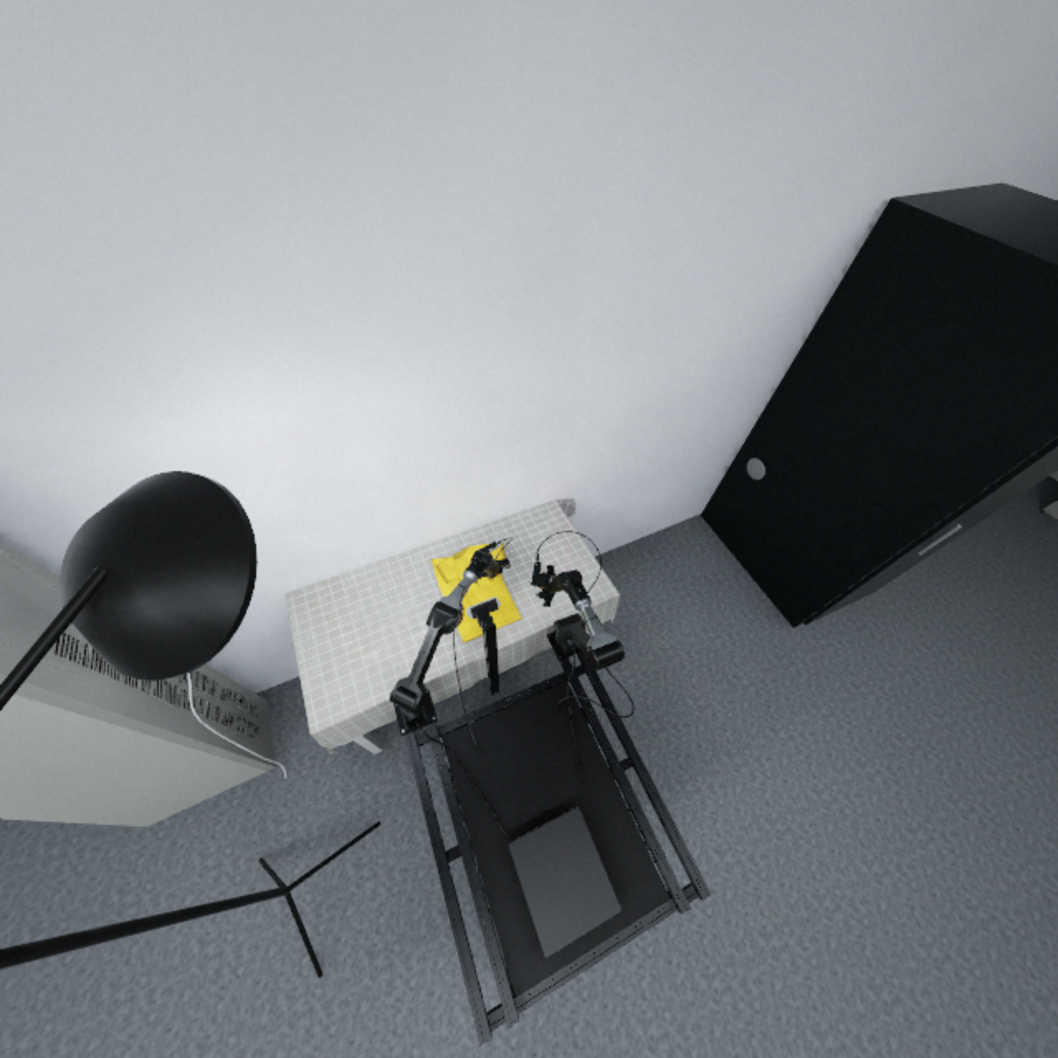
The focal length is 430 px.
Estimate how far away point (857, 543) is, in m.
1.977
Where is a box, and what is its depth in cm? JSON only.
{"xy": [554, 853], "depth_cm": 121.2}
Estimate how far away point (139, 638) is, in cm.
62.0
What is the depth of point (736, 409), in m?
2.154
